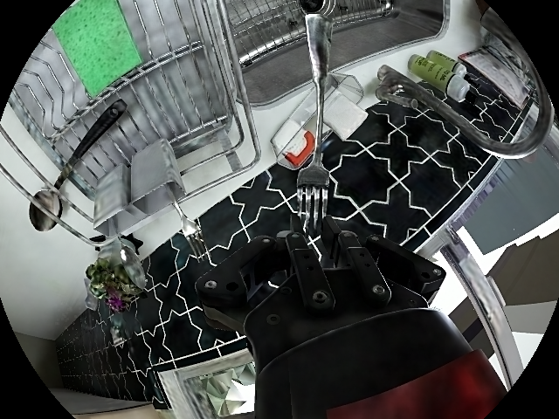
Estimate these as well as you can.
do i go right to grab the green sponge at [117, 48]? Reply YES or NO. NO
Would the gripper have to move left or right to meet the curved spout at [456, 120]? right
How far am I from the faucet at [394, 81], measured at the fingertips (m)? 0.402
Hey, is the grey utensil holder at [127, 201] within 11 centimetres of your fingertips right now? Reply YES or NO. NO
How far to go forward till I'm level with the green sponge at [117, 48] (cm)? 1.3
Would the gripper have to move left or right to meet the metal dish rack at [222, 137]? left
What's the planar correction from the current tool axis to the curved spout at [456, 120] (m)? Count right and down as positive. [0.322, -0.143]
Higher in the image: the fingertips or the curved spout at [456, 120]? the curved spout at [456, 120]
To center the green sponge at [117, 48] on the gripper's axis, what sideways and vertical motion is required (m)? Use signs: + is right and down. [-0.196, -0.192]
